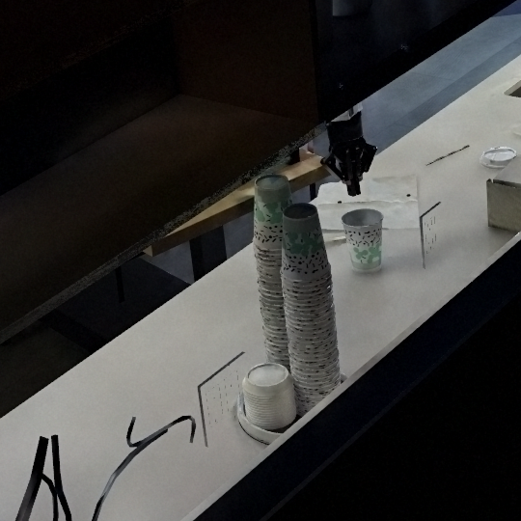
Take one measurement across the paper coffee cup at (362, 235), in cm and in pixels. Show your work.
True size ≈ 13.9 cm
Opposite edges: (362, 208), (362, 273)
Size in pixels = 273 - 208 = 65 px
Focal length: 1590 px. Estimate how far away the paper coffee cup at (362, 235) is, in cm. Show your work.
Depth = focal length * true size / size in pixels = 1590 * 13.9 / 65 = 340.0 cm
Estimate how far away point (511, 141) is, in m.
3.87
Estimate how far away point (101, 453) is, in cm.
287.9
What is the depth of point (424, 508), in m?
3.12
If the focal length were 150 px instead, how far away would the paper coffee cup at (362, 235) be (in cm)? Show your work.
Depth = focal length * true size / size in pixels = 150 * 13.9 / 65 = 32.1 cm
